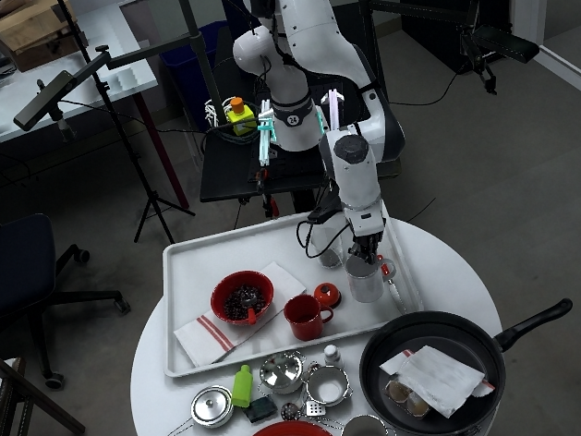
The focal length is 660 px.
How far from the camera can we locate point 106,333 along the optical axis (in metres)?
2.70

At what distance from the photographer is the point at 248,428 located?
1.47 metres

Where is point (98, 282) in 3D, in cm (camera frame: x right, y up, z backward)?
(-85.2, -28.5, -291.8)

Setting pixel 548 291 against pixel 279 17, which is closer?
pixel 279 17

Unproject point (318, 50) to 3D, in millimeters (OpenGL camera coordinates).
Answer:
(57, 346, -1357)

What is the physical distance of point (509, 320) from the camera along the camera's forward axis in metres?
2.38

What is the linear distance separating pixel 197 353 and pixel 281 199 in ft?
4.99

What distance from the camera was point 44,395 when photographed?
2.14m

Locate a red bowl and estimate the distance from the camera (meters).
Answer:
(218, 308), 1.677 meters

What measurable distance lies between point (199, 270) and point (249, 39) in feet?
2.11

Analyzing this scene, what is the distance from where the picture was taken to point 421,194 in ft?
9.57

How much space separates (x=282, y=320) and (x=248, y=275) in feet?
0.51

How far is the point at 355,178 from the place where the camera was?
1313 millimetres

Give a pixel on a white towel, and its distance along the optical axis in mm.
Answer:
[415,373], 1362 mm

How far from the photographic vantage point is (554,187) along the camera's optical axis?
9.156 feet

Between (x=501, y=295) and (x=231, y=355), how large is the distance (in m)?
1.26

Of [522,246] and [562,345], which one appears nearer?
[562,345]

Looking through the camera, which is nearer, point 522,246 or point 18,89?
point 522,246

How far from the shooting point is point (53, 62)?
2887 millimetres
